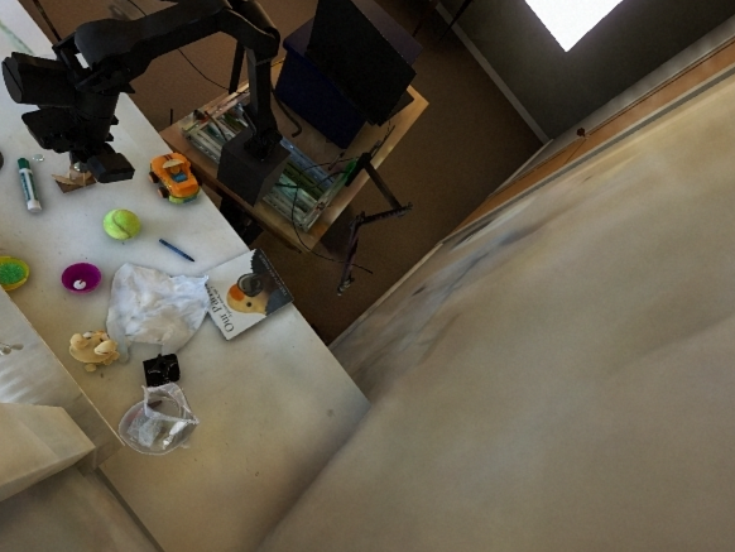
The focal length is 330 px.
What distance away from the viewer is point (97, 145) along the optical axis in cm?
56.5

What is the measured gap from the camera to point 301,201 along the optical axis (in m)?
1.16

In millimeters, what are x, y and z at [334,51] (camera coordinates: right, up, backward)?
(-112, 737, -1071)

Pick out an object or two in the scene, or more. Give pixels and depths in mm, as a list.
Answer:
- crumpled white sheet (144, 301): 662 mm
- clear plastic bag (139, 420): 563 mm
- black clamp (159, 366): 561 mm
- book (230, 289): 759 mm

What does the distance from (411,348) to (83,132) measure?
2.970ft

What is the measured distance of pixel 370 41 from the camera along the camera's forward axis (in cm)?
95.8

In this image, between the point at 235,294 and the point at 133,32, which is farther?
the point at 235,294

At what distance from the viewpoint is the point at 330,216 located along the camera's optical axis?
1.23 meters

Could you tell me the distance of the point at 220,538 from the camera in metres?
0.62

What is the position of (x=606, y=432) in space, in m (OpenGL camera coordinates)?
(0.256, -0.168, -0.376)

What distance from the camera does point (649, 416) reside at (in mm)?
361

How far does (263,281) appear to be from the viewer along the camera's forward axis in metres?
0.80

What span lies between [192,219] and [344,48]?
0.72 m

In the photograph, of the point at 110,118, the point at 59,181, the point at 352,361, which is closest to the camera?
the point at 110,118

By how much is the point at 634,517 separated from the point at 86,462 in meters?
0.70

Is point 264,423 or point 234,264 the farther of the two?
point 234,264

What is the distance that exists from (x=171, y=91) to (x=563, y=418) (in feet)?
8.42

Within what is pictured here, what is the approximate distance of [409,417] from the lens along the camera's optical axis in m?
0.68
